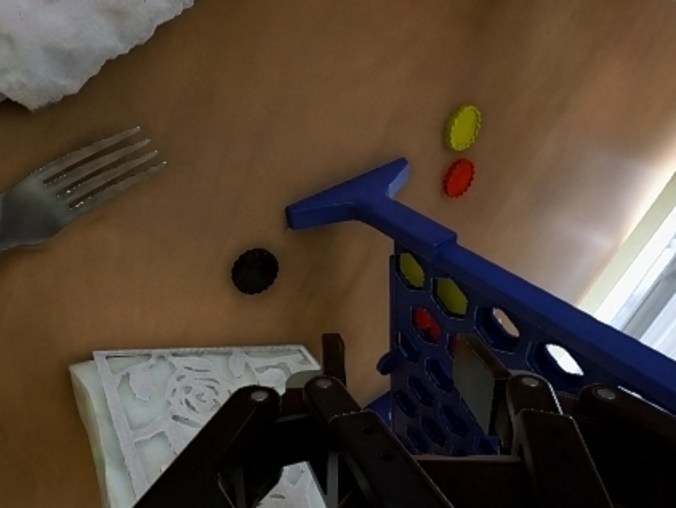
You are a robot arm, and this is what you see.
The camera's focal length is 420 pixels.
Prompt: the camera and the silver fork at 15,223 more than 10 cm apart?
a: No
b: Yes
Response: b

Prompt: Depth to the white rectangular block at 143,377, please.
a: 41.5 cm
b: 22.5 cm
Response: b

Prompt: Now find how far the white rectangular block at 143,377 is from the point at 657,55.
a: 104.3 cm
b: 57.0 cm
c: 31.1 cm
d: 190.9 cm
Response: b

Prompt: How far away does the point at 657,55 sit from the point where this was shot?
a: 23.3 cm
b: 46.7 cm
Response: b

